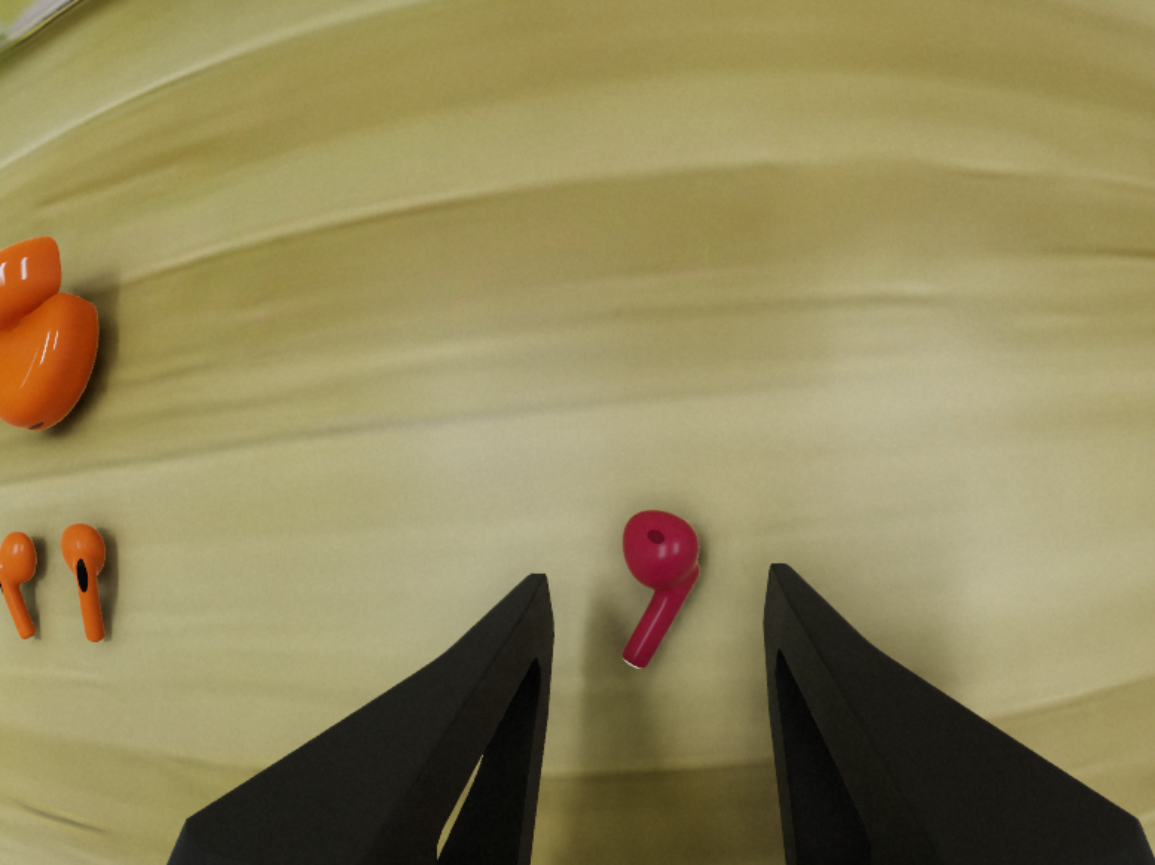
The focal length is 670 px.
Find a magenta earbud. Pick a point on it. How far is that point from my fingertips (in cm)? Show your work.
Where the fingertips would meet: at (657, 598), depth ≈ 11.5 cm
Magenta earbud: at (654, 540), depth ≈ 13.2 cm
Forward = object depth − fingertip depth = 13.2 − 11.5 = 1.7 cm
Right of the fingertips ≈ -0.1 cm
Down from the fingertips ≈ -0.8 cm
Distance = √(forward² + right² + down²) = √(1.7² + (-0.1)² + (-0.8)²) = 1.9 cm
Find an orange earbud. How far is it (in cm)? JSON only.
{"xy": [89, 556], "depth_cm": 13.3}
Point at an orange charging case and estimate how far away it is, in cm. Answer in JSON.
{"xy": [18, 378], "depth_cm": 12.5}
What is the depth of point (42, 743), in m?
0.135
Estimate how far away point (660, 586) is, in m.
0.134
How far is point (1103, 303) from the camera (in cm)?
15.2
